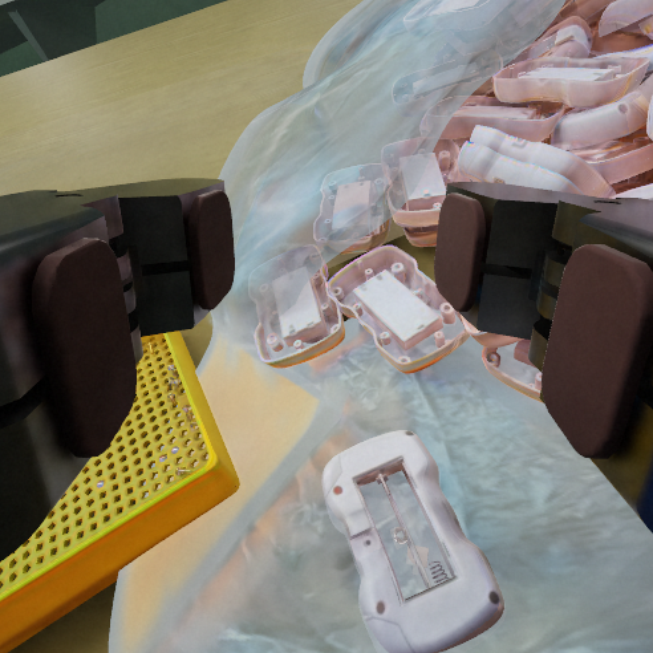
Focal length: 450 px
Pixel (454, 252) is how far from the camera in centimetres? 12.3
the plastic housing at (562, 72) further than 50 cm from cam Nope
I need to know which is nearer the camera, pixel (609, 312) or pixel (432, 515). pixel (609, 312)
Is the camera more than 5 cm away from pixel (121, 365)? Yep
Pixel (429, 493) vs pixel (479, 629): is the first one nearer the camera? Nope
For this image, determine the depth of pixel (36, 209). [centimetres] 7.2
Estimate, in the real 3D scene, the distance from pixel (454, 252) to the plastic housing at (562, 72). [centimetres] 26.9
